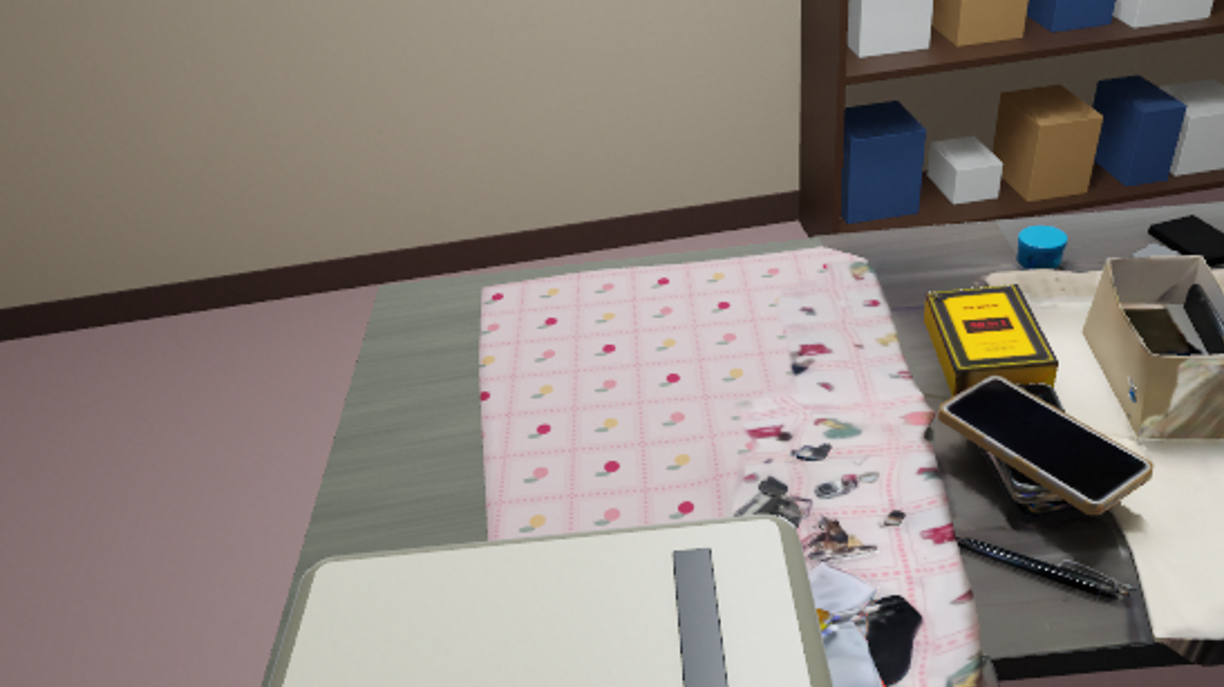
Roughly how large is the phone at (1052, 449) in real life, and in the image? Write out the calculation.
Physical size: about 17.9 cm
Edge pixels: (957, 395), (1129, 493)
Apparent size = sqrt((1129 - 957)^2 + (493 - 395)^2) = 198 px
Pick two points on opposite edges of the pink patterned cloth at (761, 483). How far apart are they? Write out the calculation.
Physical size: about 42.0 cm
Edge pixels: (488, 512), (937, 465)
Apparent size = sqrt((937 - 488)^2 + (512 - 465)^2) = 451 px
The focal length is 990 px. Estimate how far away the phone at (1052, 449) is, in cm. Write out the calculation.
Distance = focal length * physical size / apparent size = 990 * 17.9 / 198 = 89.5 cm
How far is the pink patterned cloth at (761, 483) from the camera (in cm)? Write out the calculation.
Distance = focal length * physical size / apparent size = 990 * 42.0 / 451 = 92.2 cm
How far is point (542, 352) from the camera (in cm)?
111.1
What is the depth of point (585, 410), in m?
1.02
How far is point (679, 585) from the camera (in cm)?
60.5
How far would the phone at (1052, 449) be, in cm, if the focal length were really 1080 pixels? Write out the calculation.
Distance = focal length * physical size / apparent size = 1080 * 17.9 / 198 = 97.6 cm
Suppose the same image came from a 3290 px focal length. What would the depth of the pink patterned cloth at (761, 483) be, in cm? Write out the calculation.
Distance = focal length * physical size / apparent size = 3290 * 42.0 / 451 = 306.4 cm
